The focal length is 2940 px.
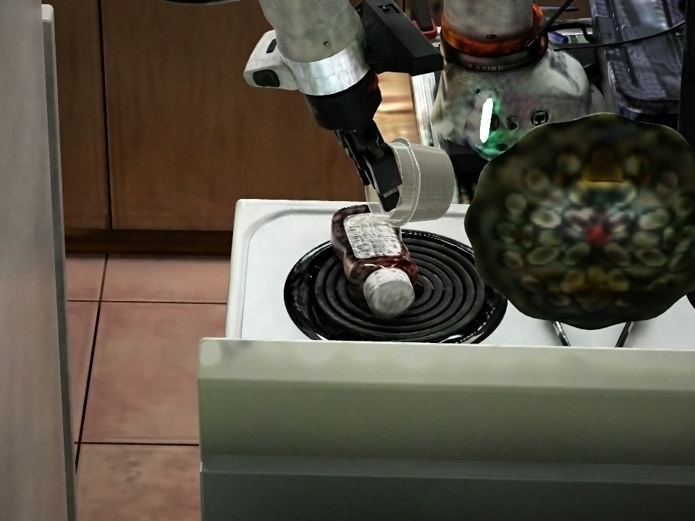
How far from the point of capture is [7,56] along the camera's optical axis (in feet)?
9.77

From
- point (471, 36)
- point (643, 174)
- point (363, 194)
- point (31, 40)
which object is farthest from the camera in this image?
point (363, 194)

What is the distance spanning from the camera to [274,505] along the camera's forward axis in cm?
281.8

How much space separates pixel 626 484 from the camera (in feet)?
9.16

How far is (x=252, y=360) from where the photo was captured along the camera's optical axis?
276.8 centimetres

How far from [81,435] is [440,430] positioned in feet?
5.56

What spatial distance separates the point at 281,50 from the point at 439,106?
0.77 meters

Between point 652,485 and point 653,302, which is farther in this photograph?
point 652,485

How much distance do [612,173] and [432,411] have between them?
368 millimetres

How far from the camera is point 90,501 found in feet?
14.07

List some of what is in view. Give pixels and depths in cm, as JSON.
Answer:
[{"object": "sauce bottle", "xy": [366, 250], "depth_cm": 322.2}, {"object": "burner", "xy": [396, 335], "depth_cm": 318.1}, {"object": "multicolored scalloped disc", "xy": [578, 205], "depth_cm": 253.3}]

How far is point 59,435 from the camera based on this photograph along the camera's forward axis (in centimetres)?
361.6

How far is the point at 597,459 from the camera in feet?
9.22

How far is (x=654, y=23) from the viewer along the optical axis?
11.958 feet

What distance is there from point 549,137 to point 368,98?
51.1cm

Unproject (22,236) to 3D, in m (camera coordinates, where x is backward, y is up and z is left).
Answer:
(-3.148, 0.025, 0.348)

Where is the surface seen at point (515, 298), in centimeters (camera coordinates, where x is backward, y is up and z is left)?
(-261.4, -3.4, -15.0)
